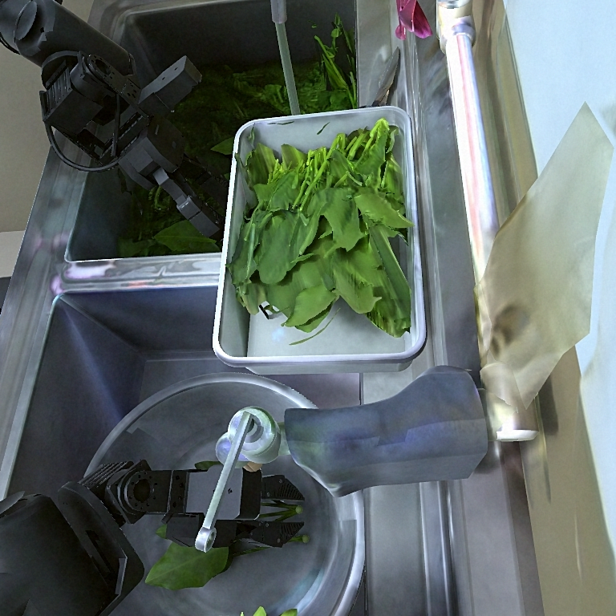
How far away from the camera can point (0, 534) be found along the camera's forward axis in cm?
38.3

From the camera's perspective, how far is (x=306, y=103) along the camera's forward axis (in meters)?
0.913

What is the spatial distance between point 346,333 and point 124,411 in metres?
0.452

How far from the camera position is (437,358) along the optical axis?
1.744ft

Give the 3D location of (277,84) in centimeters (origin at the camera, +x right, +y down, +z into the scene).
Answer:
(-5.9, -42.3, 94.3)

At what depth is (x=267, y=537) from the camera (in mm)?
599

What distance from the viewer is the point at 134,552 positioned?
17.76 inches

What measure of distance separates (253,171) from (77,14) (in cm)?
71.4

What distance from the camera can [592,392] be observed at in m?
0.239

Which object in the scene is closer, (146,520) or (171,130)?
(171,130)

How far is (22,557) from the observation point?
388 mm

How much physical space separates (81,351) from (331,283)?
0.418 metres

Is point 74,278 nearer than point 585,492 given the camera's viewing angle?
No

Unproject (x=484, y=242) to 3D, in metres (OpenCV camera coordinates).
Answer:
(0.112, -0.041, 0.315)

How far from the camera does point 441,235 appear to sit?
1.610ft

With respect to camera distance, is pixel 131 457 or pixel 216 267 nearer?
pixel 216 267

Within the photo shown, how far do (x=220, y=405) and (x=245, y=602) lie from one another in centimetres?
26.9
